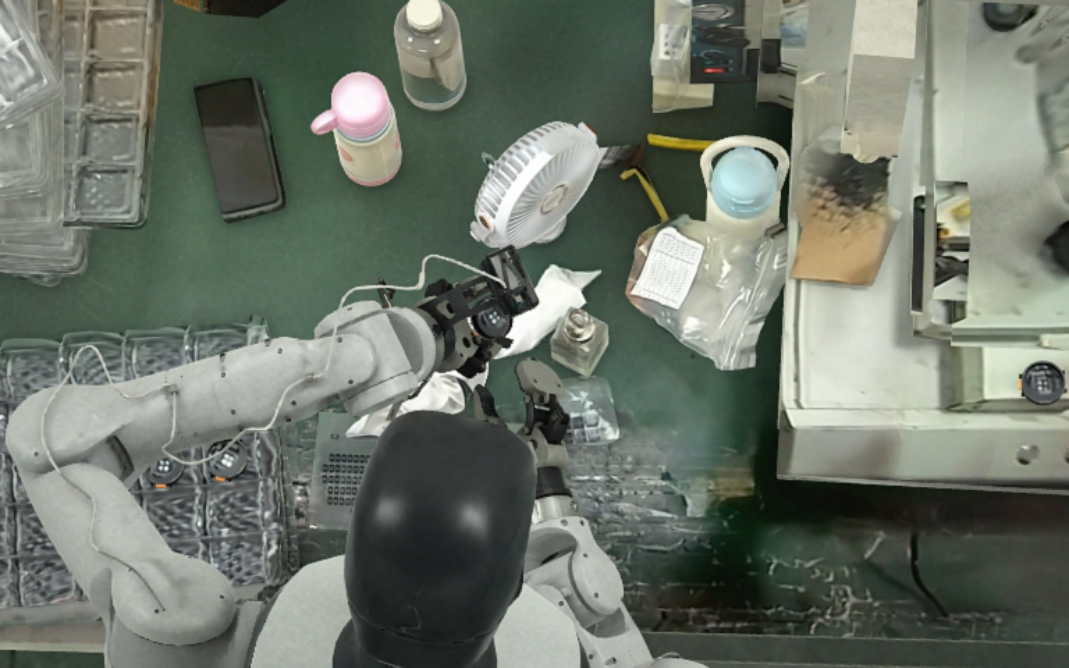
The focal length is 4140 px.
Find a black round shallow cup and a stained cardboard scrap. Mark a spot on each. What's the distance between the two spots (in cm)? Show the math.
Black round shallow cup: pixel (1051, 377), depth ≈ 437.3 cm
Stained cardboard scrap: pixel (835, 240), depth ≈ 441.7 cm
Offset in the image plane ≈ 26.8 cm
Depth offset = 441.7 - 437.3 = 4.4 cm
Straight-line distance = sqrt(offset in the image plane^2 + depth offset^2) = sqrt(26.8^2 + 4.4^2) = 27.2 cm
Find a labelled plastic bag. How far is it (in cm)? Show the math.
Pixel: (692, 288)
Edge pixels: (626, 287), (777, 295)
Apparent size = sqrt((777 - 626)^2 + (295 - 287)^2) = 151 px
True size ≈ 17.3 cm
Distance = focal length * true size / apparent size = 4140 * 17.3 / 151 = 474.3 cm
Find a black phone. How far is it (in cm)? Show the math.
Pixel: (228, 107)
Edge pixels: (225, 79), (257, 216)
Apparent size = sqrt((257 - 225)^2 + (216 - 79)^2) = 141 px
True size ≈ 16.6 cm
Distance = focal length * true size / apparent size = 4140 * 16.6 / 141 = 487.4 cm
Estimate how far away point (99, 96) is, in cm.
452.1
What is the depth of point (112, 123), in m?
4.513
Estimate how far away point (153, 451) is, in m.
4.117
